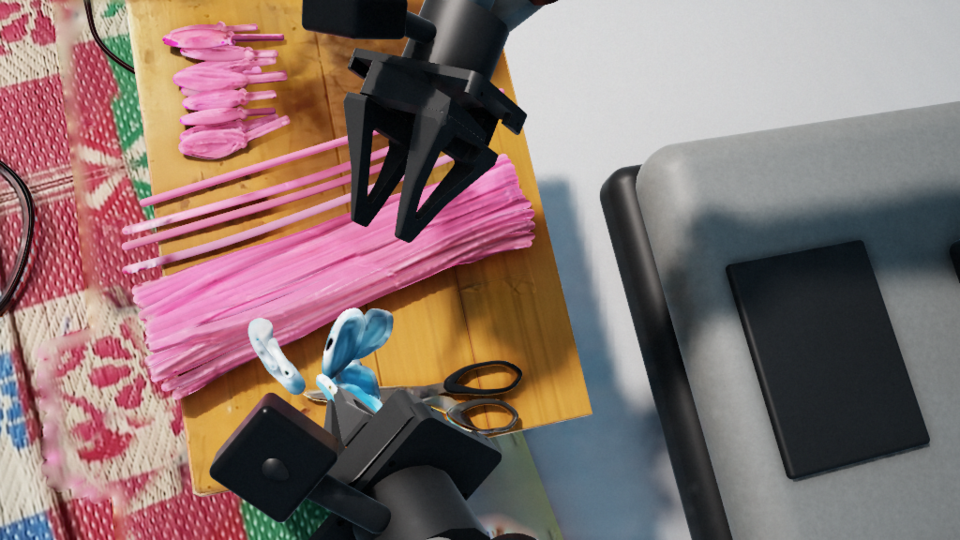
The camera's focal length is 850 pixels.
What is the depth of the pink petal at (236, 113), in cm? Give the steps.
Actual size ≈ 7.2 cm
Endpoints: (180, 119), (275, 110)
Apparent size = √((275 − 180)² + (119 − 110)²) = 95 px
Distance from the camera = focal length × actual size ÷ apparent size = 850 × 7.2 ÷ 95 = 64.4 cm
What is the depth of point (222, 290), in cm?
58.8
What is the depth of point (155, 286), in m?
0.596
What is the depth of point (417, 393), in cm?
63.8
